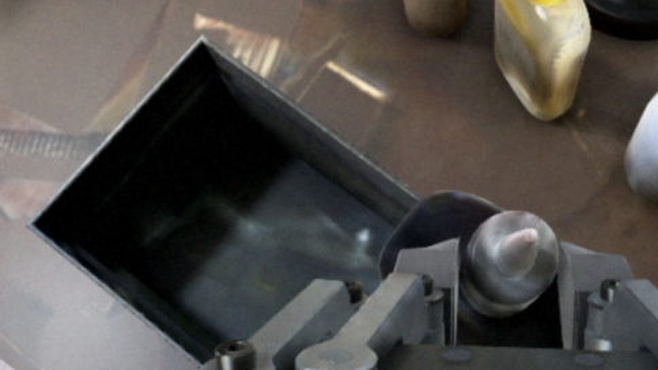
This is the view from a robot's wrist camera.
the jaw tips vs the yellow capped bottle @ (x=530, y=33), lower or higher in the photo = lower
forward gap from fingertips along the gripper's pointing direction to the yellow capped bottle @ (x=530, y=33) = 16.2 centimetres
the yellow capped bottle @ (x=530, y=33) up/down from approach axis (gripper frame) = 4.4 centimetres up
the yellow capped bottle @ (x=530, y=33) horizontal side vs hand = right
